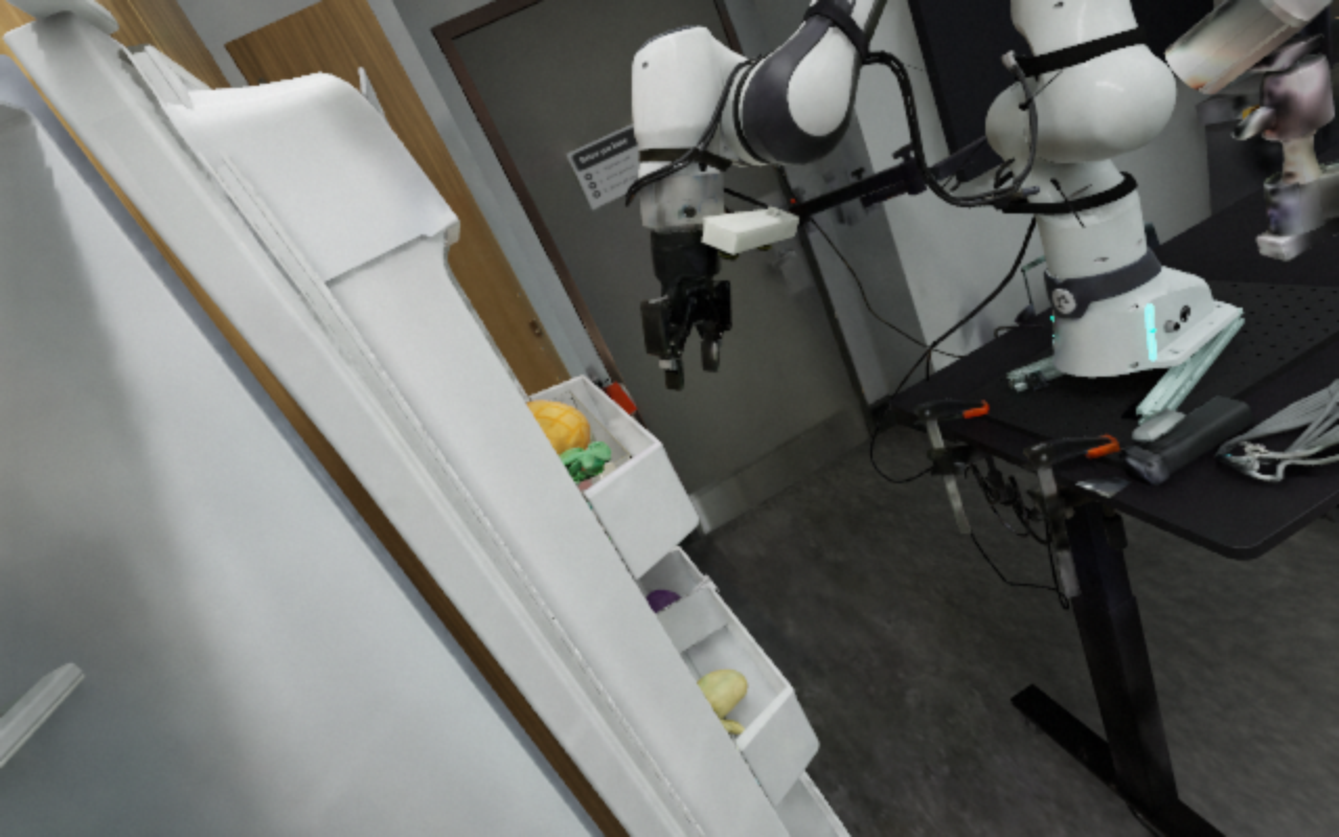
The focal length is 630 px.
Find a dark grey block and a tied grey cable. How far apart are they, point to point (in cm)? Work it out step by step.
Dark grey block: pixel (1170, 432), depth: about 73.9 cm
Tied grey cable: pixel (1310, 409), depth: about 71.4 cm
Difference across the image: about 14.2 cm
Depth difference = 73.9 - 71.4 = 2.5 cm
Straight-line distance = sqrt(difference across the image^2 + depth difference^2) = sqrt(14.2^2 + 2.5^2) = 14.4 cm
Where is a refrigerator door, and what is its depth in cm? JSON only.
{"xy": [300, 155], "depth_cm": 40.3}
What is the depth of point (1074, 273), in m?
0.812
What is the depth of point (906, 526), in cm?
232.4
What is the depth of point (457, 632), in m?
0.826
